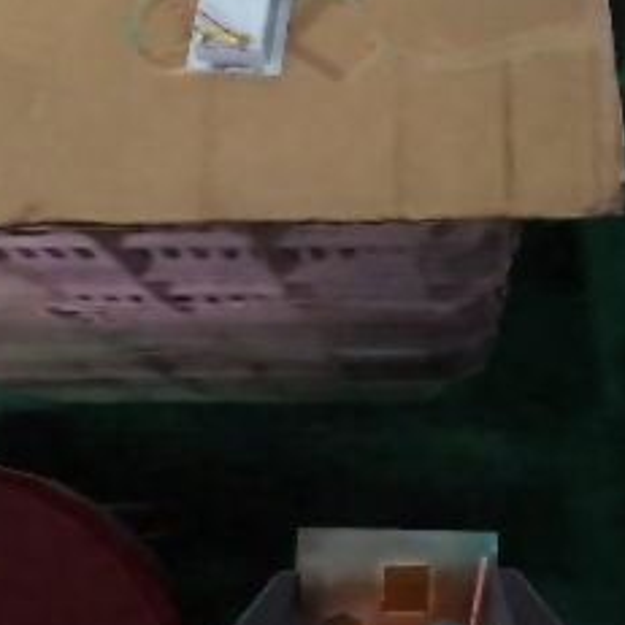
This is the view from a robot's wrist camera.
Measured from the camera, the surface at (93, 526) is 406 millimetres away.
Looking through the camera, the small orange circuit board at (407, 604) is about 110 millimetres away.
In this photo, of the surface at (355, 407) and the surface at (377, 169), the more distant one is the surface at (355, 407).
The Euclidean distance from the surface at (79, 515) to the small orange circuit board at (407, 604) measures 330 millimetres.
